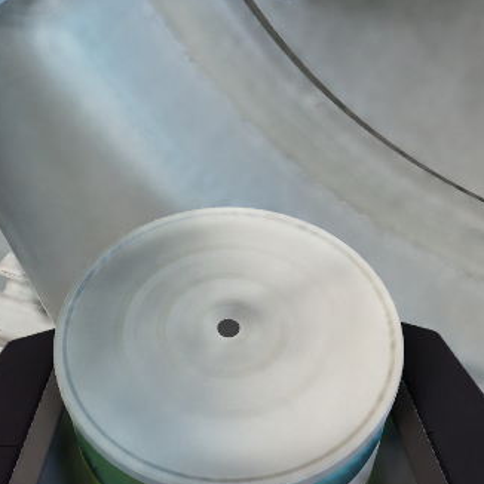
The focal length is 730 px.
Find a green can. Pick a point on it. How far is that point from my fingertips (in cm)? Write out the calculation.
Where the fingertips would meet: pixel (229, 378), depth ≈ 11.6 cm
Green can: pixel (285, 398), depth ≈ 8.5 cm
Forward = object depth - fingertip depth = 8.5 - 11.6 = -3.1 cm
Right of the fingertips ≈ 0.6 cm
Down from the fingertips ≈ -0.6 cm
Distance = √(forward² + right² + down²) = √((-3.1)² + 0.6² + (-0.6)²) = 3.2 cm
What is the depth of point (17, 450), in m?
0.084
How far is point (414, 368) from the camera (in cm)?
9.7
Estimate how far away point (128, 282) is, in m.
0.098
